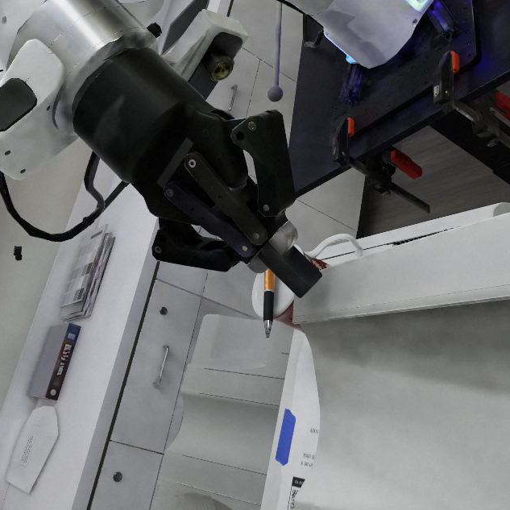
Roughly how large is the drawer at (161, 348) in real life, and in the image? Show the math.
True span ≈ 44.2 cm
Endpoints: (136, 447), (177, 288)
Apparent span = sqrt((177 - 136)^2 + (447 - 288)^2) = 164 px
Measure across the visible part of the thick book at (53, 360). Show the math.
True span ≈ 24.2 cm
Endpoints: (41, 398), (66, 323)
Apparent span = sqrt((66 - 41)^2 + (398 - 323)^2) = 79 px
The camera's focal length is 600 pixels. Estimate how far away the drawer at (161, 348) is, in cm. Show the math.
Depth = focal length * true span / apparent span = 600 * 44.2 / 164 = 161.7 cm
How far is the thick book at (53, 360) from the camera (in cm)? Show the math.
Depth = focal length * true span / apparent span = 600 * 24.2 / 79 = 183.8 cm
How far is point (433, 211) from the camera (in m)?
2.039
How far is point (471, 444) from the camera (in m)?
0.307
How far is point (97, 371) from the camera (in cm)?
166.0
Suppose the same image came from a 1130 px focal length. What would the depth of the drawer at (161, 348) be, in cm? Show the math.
Depth = focal length * true span / apparent span = 1130 * 44.2 / 164 = 304.5 cm
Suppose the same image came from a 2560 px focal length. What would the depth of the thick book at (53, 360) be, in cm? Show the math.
Depth = focal length * true span / apparent span = 2560 * 24.2 / 79 = 784.2 cm
